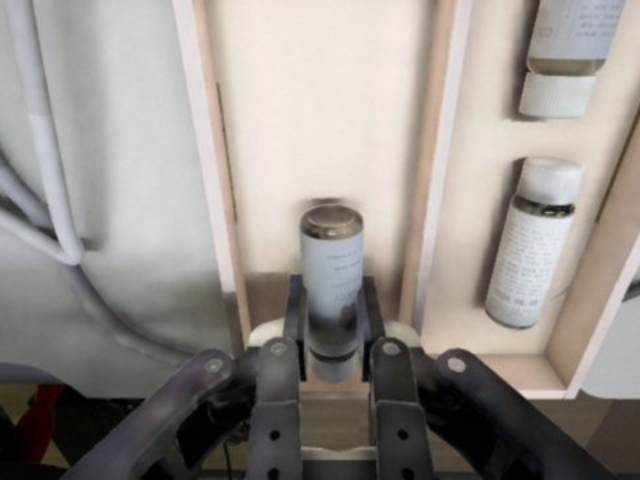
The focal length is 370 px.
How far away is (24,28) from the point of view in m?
0.11

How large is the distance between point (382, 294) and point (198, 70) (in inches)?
5.21

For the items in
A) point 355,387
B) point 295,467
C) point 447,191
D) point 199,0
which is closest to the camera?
point 295,467

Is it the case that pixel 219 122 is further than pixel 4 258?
No

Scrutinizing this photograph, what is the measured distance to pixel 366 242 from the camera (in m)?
0.18

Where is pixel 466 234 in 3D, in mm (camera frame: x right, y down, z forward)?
(70, -3, 175)

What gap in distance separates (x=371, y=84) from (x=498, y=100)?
0.05 meters

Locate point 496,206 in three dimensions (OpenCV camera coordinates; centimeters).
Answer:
(8.1, -1.6, 16.8)

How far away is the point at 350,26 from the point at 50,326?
23.1 cm

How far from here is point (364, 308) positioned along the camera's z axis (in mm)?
134

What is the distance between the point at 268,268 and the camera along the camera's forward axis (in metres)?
0.19

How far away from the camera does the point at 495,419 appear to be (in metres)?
0.09

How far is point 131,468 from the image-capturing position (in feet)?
0.27

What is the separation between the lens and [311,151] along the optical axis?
157 mm

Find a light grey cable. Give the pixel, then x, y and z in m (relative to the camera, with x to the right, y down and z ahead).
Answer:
[11, 182], at (-0.138, -0.026, 0.166)

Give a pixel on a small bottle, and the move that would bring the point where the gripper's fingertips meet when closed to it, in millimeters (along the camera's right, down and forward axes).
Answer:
(335, 247), offset (0, -21, -31)

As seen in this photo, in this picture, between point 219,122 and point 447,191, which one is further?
point 447,191

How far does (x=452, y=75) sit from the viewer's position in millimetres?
120

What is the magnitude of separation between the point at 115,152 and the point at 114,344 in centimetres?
12.6
